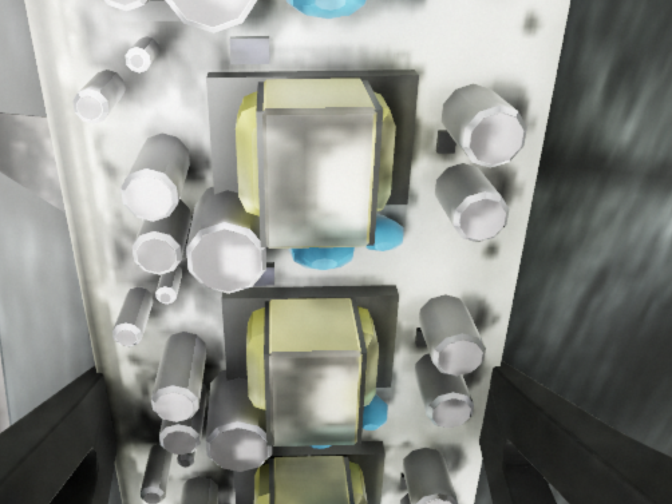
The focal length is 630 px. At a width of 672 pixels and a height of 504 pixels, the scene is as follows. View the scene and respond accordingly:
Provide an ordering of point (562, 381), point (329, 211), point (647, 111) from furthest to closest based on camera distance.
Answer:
point (562, 381) > point (647, 111) > point (329, 211)

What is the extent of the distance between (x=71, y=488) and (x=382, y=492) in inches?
2.26

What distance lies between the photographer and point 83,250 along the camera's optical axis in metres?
0.092

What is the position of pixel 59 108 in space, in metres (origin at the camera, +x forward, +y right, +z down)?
(0.081, -0.037, -0.019)

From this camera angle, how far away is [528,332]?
114mm

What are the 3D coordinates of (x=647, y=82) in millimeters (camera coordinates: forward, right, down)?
(93, 44, -24)

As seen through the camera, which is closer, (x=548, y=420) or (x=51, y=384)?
(x=548, y=420)

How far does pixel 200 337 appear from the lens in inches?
4.01

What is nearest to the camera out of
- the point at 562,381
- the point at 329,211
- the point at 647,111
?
the point at 329,211

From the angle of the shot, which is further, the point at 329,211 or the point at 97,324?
the point at 97,324

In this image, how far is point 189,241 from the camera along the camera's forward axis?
7.9 cm

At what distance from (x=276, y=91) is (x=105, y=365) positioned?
57mm

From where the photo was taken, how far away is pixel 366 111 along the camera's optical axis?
6.9 cm

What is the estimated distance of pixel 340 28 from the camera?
0.079m

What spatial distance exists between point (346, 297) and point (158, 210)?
0.034 meters

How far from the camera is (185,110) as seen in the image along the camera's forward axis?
83mm

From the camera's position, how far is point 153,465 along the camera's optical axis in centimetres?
10.8

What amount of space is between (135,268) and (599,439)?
6.8 cm

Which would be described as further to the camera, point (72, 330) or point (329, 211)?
point (72, 330)

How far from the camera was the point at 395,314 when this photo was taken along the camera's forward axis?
0.099 metres

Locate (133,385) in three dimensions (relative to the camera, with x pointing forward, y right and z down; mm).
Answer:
(106, -35, 23)

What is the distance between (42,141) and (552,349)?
0.092 meters

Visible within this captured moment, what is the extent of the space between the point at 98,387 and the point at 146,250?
0.034 metres
